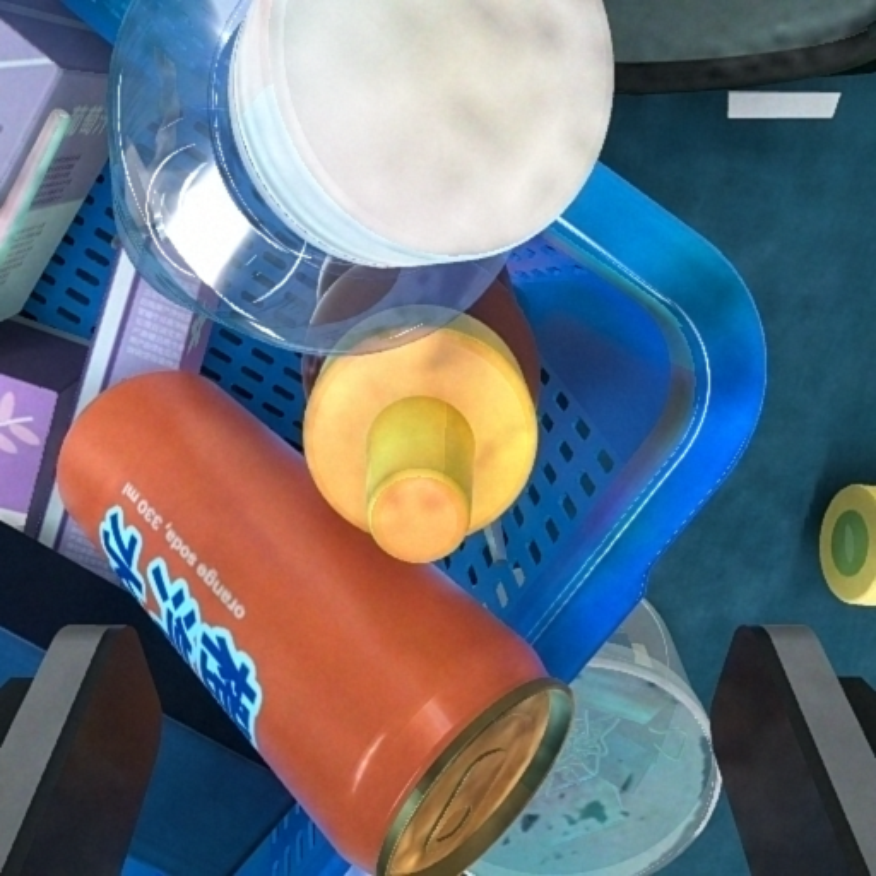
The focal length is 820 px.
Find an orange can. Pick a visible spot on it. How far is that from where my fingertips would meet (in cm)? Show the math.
Where the fingertips would meet: at (436, 670), depth ≈ 9.7 cm
Orange can: at (327, 702), depth ≈ 15.3 cm
Ahead = object depth − fingertip depth = 15.3 − 9.7 = 5.6 cm
Right of the fingertips ≈ -2.1 cm
Down from the fingertips ≈ 2.2 cm
Straight-line distance = √(ahead² + right² + down²) = √(5.6² + (-2.1)² + 2.2²) = 6.4 cm
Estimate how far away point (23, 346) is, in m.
0.25
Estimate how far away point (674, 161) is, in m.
0.25
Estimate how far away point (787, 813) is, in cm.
8.0
